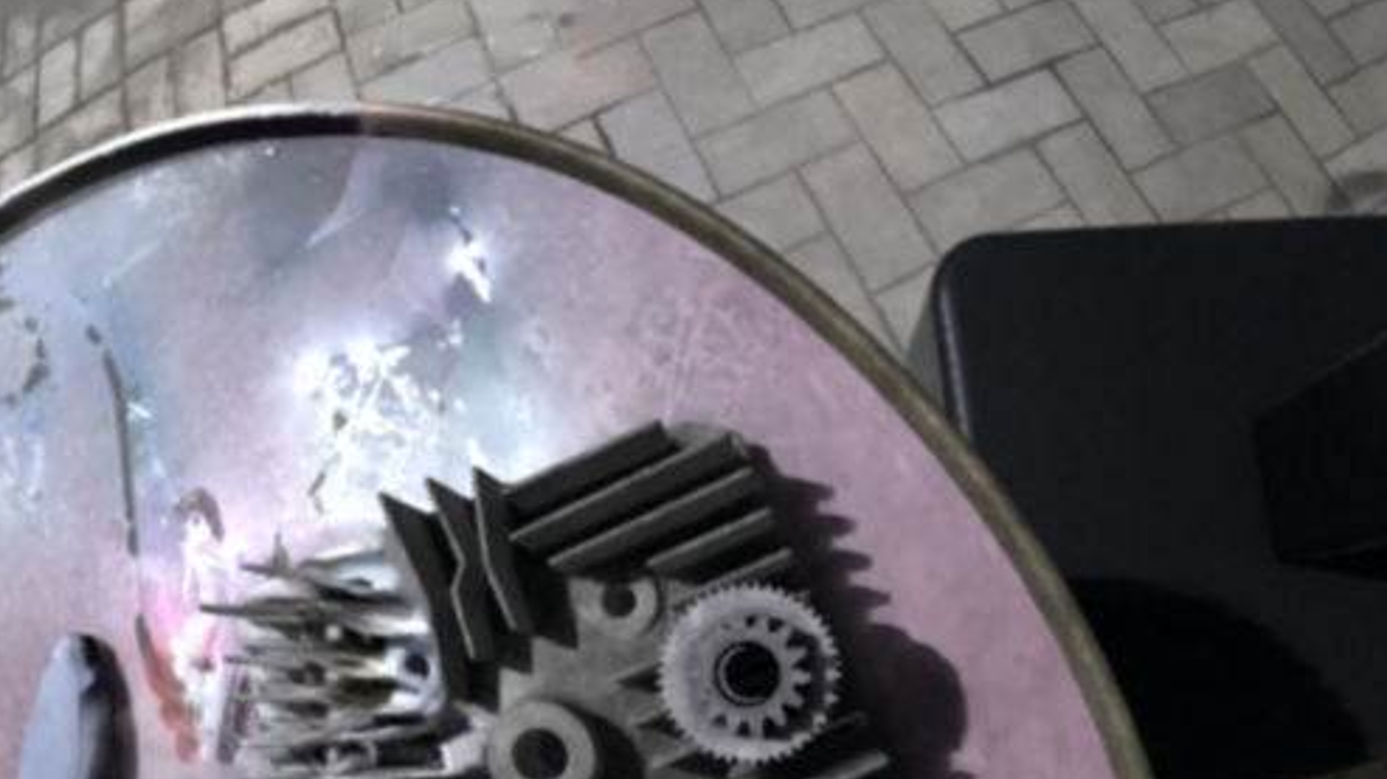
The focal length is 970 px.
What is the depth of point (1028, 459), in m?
0.854
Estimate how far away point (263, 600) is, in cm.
24.0
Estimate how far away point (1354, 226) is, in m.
0.936
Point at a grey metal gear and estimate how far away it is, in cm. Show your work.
Position in the image: (789, 726)
Edges: (658, 673), (841, 673)
Apparent size = 841 - 658 = 183 px
Physical size: about 4.0 cm
Depth = focal length * physical size / apparent size = 970 * 4.0 / 183 = 21.2 cm
